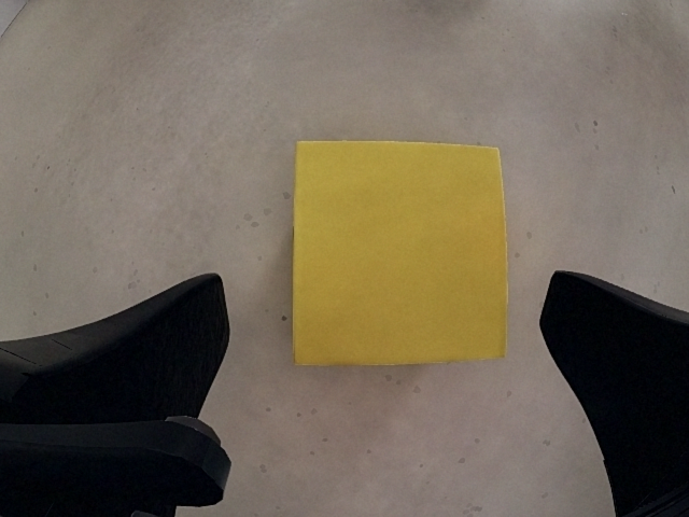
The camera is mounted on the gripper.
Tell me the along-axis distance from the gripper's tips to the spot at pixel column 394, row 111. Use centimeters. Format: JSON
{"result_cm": 8.5}
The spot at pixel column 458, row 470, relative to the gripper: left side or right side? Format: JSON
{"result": "right"}
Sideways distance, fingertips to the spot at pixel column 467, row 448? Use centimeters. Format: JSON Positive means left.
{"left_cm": -4.4}
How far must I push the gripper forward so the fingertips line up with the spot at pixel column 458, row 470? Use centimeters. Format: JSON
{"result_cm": 0.9}
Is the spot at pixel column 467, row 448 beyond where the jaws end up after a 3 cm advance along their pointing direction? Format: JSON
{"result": false}
